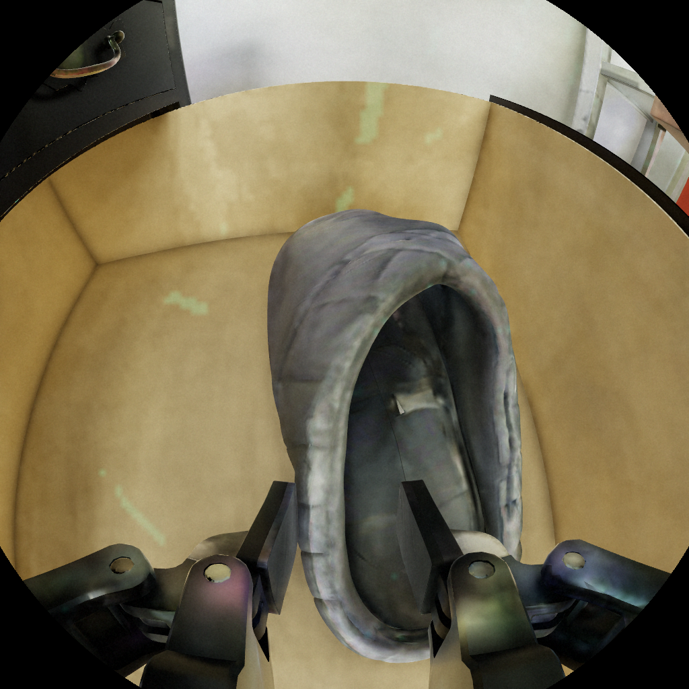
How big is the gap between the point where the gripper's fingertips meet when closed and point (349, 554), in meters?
0.029

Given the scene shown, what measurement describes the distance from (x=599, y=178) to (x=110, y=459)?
1.014 feet

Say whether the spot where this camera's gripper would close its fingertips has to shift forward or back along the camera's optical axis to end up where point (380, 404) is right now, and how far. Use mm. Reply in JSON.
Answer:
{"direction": "forward", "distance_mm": 37}

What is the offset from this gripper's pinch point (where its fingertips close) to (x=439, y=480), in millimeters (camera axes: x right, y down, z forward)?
(37, 3, 21)

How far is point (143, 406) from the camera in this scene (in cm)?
14.3

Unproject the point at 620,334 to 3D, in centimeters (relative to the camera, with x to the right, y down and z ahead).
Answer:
(11.7, -0.4, 7.4)

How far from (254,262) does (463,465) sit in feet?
0.675

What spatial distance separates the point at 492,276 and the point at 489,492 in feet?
0.528

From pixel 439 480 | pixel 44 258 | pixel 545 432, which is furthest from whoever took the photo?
pixel 44 258

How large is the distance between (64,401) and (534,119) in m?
0.399

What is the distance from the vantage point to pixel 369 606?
6.9 cm

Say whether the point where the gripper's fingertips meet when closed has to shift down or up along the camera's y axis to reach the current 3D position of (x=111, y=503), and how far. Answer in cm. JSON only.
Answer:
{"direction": "down", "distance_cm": 4.5}

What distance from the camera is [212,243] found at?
233 mm

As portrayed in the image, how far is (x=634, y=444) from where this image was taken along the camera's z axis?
0.062 metres

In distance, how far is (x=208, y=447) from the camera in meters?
0.132

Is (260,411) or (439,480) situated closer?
(439,480)

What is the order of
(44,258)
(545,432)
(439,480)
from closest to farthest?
(439,480), (545,432), (44,258)

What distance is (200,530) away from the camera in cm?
10.6

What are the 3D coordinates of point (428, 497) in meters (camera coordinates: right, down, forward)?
(0.023, 0.042, 0.065)

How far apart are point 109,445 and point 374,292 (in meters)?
0.188

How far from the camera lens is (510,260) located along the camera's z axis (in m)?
0.161

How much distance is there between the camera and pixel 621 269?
0.070 meters

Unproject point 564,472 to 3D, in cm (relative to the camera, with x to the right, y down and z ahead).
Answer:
(11.9, 6.9, 10.3)

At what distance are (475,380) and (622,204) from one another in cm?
10.4

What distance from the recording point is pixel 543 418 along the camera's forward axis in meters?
0.129

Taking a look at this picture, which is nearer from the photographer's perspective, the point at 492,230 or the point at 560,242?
the point at 560,242

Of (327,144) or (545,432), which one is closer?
(545,432)
